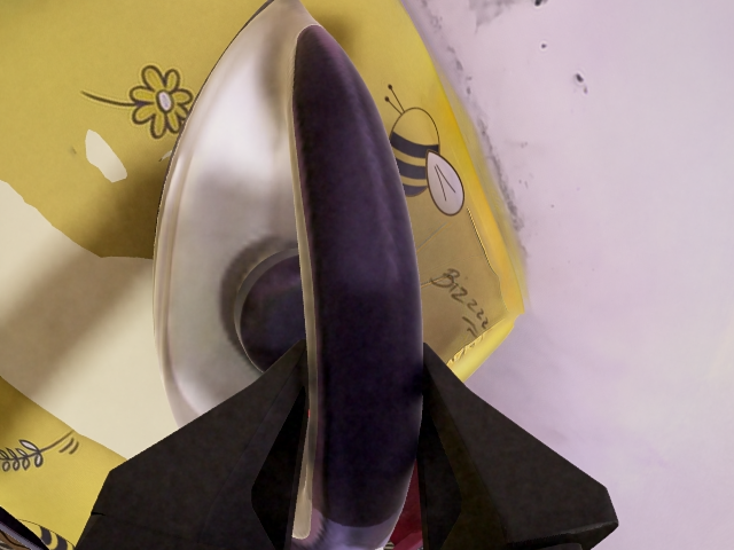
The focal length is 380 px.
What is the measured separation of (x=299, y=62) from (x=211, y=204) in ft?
0.20

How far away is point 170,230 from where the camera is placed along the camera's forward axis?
0.469 feet

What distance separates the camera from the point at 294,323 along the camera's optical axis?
133mm

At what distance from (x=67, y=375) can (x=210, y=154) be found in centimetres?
18.3

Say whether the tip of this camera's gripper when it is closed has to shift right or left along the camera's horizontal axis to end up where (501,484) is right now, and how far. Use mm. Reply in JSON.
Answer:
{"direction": "right", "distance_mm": 21}

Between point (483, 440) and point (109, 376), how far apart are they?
0.790 ft

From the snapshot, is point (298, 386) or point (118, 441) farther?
point (118, 441)

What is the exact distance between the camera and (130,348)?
8.26 inches

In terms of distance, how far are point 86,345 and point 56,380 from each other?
36 millimetres

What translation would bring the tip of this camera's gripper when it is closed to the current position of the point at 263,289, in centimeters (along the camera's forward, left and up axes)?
(0.9, 3.4, 2.1)

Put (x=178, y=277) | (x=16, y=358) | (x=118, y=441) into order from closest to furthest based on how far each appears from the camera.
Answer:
(x=178, y=277) < (x=16, y=358) < (x=118, y=441)

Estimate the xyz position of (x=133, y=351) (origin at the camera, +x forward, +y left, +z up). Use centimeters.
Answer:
(21.1, 15.1, -4.9)

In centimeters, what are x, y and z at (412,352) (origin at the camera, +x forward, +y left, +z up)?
(9.1, -1.1, -1.9)

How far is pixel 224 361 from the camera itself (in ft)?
0.46

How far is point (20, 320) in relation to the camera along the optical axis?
0.551ft

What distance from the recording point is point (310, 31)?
0.381 ft

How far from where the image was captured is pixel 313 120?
9.6cm

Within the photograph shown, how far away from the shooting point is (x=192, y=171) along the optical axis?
13.6cm

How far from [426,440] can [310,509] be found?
0.154 feet

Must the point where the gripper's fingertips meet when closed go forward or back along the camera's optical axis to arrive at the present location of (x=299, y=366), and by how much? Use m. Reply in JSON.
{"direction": "back", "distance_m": 0.021}

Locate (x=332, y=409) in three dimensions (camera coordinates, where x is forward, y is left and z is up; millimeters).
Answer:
(90, 9, -33)

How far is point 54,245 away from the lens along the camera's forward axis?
17.6 cm

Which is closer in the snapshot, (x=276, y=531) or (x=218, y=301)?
(x=276, y=531)

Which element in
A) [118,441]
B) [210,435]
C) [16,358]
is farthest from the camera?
[118,441]

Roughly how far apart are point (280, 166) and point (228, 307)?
57mm

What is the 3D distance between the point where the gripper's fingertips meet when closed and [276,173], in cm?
7.4

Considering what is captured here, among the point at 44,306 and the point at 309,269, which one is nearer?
the point at 309,269
